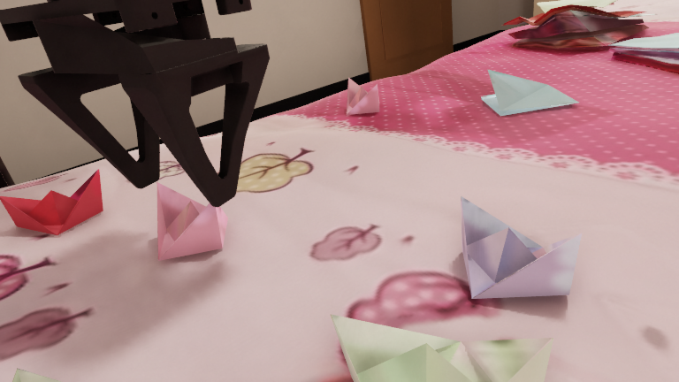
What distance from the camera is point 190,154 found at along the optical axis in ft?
0.601

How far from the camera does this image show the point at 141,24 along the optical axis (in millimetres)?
146

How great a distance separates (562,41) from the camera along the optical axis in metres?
0.626

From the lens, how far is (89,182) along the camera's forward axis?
0.295 m

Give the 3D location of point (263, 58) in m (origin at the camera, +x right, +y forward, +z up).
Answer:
(-0.036, 0.196, 0.062)

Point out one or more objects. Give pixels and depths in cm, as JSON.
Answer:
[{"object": "lavender paper boat", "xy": [502, 275], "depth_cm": 17.8}, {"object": "red paper boat", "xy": [39, 216], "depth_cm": 27.9}, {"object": "light blue folded paper", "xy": [526, 96], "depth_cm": 42.6}, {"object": "pink paper boat", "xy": [177, 233], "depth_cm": 24.5}, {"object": "light blue paper sheet", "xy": [670, 42], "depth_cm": 49.5}]

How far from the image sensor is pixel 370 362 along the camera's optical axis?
0.141 metres

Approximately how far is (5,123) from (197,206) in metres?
1.893

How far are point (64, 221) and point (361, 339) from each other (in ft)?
0.797

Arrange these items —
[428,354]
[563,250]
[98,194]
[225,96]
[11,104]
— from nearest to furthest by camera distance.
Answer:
[428,354]
[563,250]
[225,96]
[98,194]
[11,104]

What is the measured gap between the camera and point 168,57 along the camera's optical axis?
0.504 ft

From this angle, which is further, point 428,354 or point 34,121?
point 34,121

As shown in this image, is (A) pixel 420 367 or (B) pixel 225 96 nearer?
(A) pixel 420 367

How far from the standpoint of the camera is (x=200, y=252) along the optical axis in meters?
0.234

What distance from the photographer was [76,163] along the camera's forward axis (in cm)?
184.9

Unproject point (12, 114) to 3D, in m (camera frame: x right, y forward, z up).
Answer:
(-1.310, 1.668, 0.307)

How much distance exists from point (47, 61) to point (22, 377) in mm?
2021

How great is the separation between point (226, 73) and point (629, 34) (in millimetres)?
668
